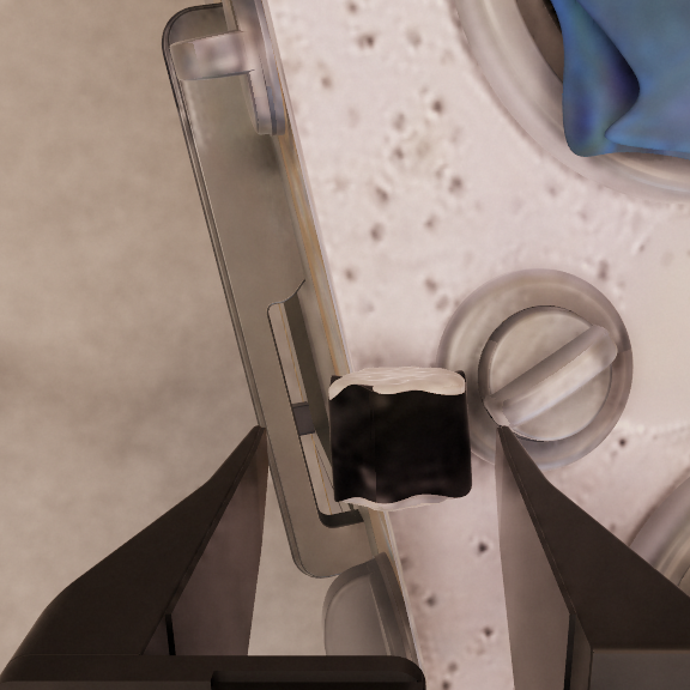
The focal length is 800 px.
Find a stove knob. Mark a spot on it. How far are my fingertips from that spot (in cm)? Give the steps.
Where the fingertips would meet: at (381, 448), depth ≈ 19.0 cm
Stove knob: at (526, 355), depth ≈ 20.1 cm
Forward = object depth - fingertip depth = 20.1 - 19.0 = 1.1 cm
Right of the fingertips ≈ 3.6 cm
Down from the fingertips ≈ -2.2 cm
Straight-line distance = √(forward² + right² + down²) = √(1.1² + 3.6² + (-2.2)²) = 4.4 cm
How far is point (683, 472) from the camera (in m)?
0.23
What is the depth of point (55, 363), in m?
0.76
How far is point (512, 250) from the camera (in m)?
0.21
